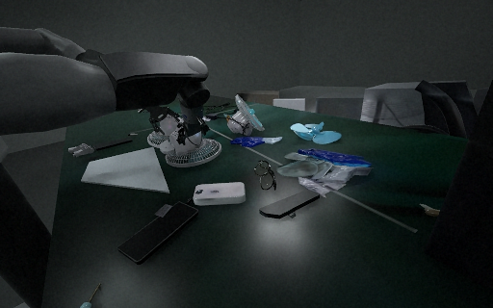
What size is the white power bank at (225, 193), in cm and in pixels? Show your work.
Actual size ≈ 13.5 cm
Endpoints: (193, 195), (245, 192)
Apparent size = sqrt((245 - 193)^2 + (195 - 192)^2) = 52 px
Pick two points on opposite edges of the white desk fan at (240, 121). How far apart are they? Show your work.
Actual size ≈ 14.9 cm
Endpoints: (232, 131), (253, 109)
Apparent size = sqrt((253 - 232)^2 + (131 - 109)^2) = 30 px
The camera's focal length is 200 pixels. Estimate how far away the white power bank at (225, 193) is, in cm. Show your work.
Depth = focal length * actual size / apparent size = 200 * 13.5 / 52 = 51.9 cm
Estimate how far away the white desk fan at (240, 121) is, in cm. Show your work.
Depth = focal length * actual size / apparent size = 200 * 14.9 / 30 = 99.3 cm
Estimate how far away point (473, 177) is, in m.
0.256
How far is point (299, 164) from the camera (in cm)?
59.7
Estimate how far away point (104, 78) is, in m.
0.282
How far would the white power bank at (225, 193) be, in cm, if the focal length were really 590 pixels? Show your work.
Depth = focal length * actual size / apparent size = 590 * 13.5 / 52 = 153.2 cm
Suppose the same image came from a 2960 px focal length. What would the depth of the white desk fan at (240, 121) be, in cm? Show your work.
Depth = focal length * actual size / apparent size = 2960 * 14.9 / 30 = 1470.1 cm
